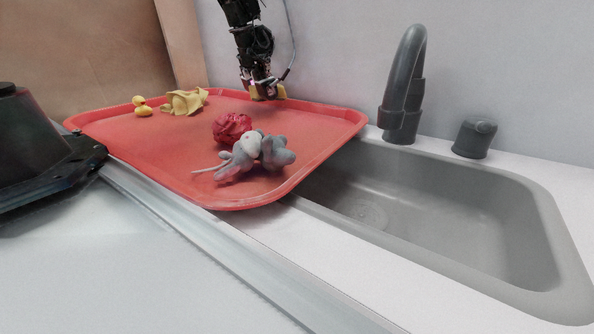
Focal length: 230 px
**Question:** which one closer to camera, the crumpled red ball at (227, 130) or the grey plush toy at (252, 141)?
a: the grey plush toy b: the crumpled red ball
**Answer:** a

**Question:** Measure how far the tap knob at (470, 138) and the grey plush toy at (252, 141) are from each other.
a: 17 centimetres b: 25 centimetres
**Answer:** b

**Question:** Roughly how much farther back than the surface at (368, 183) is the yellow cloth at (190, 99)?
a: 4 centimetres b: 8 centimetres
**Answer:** b

